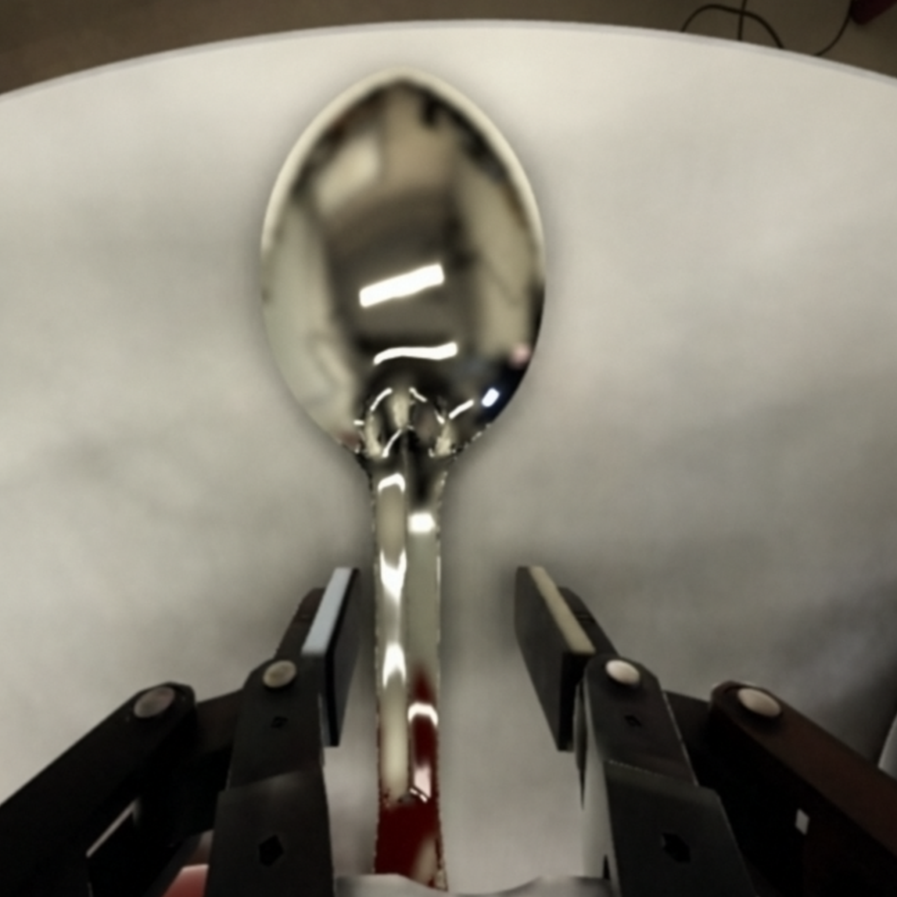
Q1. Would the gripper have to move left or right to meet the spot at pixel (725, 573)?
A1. right

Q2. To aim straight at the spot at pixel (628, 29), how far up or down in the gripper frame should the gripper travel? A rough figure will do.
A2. up 6 in

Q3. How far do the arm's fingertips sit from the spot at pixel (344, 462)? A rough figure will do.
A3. 2 in

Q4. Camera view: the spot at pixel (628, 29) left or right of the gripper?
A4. right

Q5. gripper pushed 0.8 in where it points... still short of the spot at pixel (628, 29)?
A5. no

